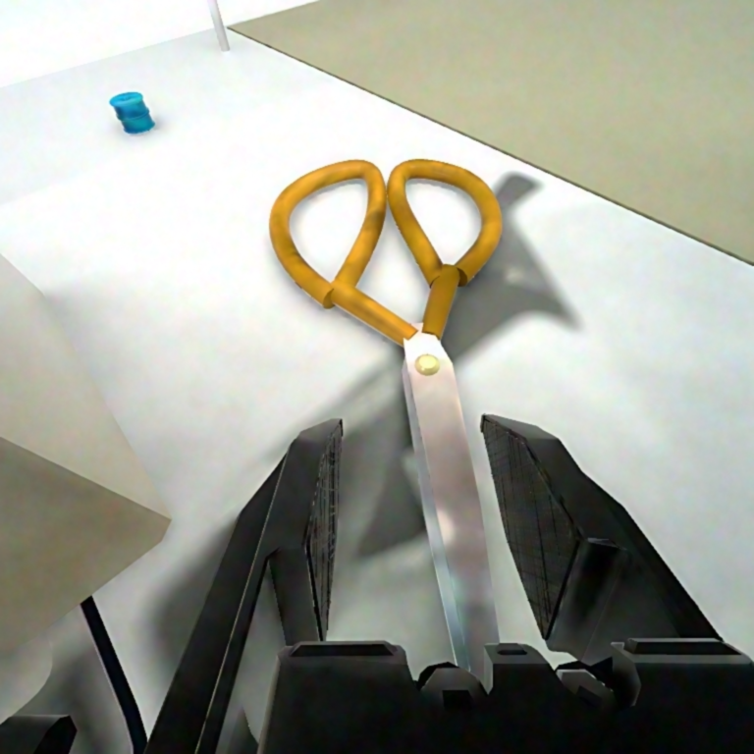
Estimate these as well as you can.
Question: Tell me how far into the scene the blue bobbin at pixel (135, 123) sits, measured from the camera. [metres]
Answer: 0.253 m.

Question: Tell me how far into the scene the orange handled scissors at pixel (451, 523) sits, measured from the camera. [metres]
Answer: 0.107 m.

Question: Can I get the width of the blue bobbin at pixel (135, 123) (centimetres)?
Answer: 1.9 cm.

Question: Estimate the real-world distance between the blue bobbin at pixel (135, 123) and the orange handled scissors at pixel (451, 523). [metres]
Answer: 0.309 m.

